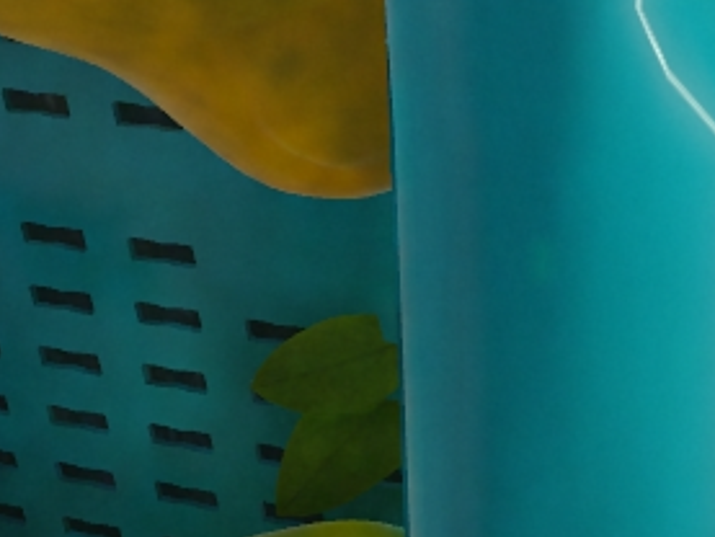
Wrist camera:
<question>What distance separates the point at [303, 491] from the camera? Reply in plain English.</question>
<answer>Close to 204mm.</answer>
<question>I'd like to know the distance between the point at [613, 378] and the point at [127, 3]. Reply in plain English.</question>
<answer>80mm</answer>
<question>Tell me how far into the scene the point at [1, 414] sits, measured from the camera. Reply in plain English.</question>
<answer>Its depth is about 226mm.</answer>
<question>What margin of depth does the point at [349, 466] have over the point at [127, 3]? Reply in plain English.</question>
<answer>That's about 69mm.</answer>
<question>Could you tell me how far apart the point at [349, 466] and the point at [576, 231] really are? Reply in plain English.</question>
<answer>Around 144mm.</answer>
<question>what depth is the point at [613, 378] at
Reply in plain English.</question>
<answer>It's roughly 62mm from the lens.</answer>
